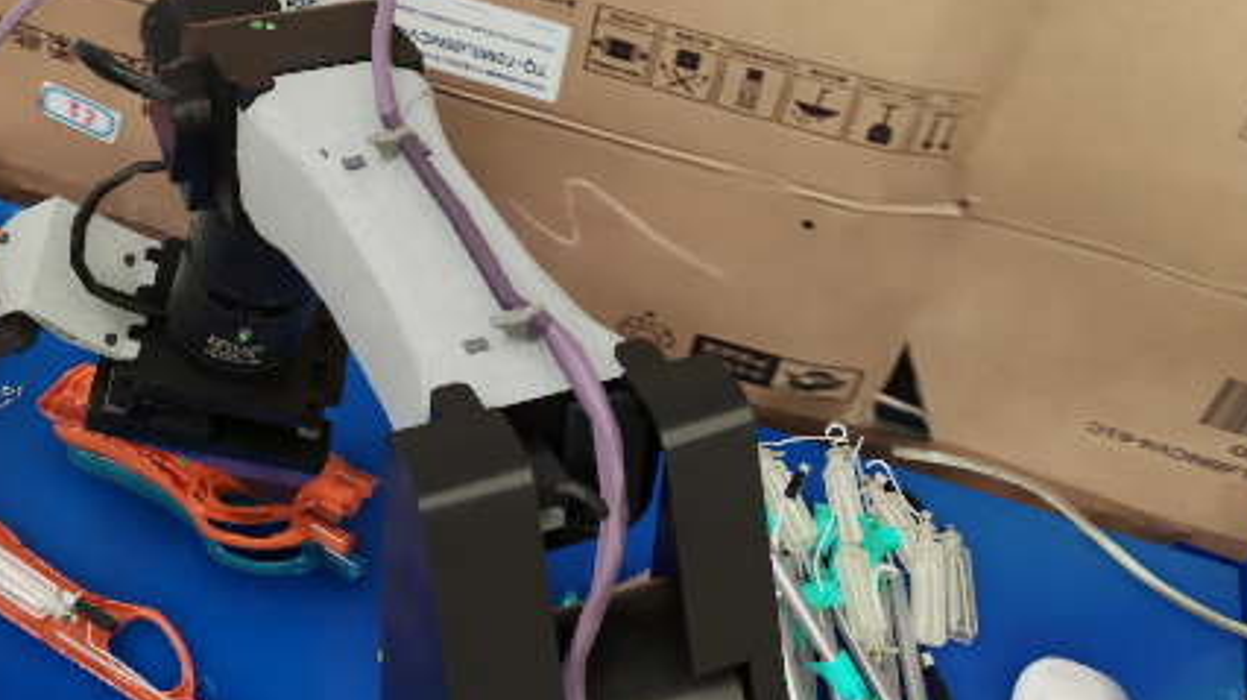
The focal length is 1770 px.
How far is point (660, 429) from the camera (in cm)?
43.5
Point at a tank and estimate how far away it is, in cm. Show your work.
Position in the image: (964, 625)
Edges: (949, 524), (963, 644)
Span in the image = sqrt((963 - 949)^2 + (644 - 524)^2) = 121 px
Actual span: about 6.2 cm
Depth = focal length * actual span / span in the image = 1770 * 6.2 / 121 = 90.7 cm
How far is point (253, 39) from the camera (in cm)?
59.6
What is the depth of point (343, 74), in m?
0.580
